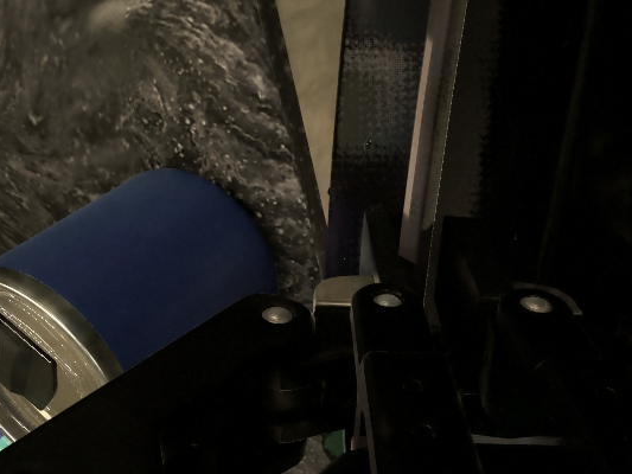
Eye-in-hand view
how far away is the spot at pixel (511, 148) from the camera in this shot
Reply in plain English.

The spot at pixel (511, 148) has a depth from the camera of 9.6 inches.

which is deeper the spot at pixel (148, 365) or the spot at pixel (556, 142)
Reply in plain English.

Of the spot at pixel (148, 365) and the spot at pixel (556, 142), the one with the larger depth is the spot at pixel (556, 142).

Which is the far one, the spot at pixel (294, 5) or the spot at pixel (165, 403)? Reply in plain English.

Comparing the spot at pixel (294, 5) with the spot at pixel (165, 403), the object at greater depth is the spot at pixel (294, 5).

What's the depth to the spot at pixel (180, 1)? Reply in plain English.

Looking through the camera, the spot at pixel (180, 1) is about 11.2 inches away.

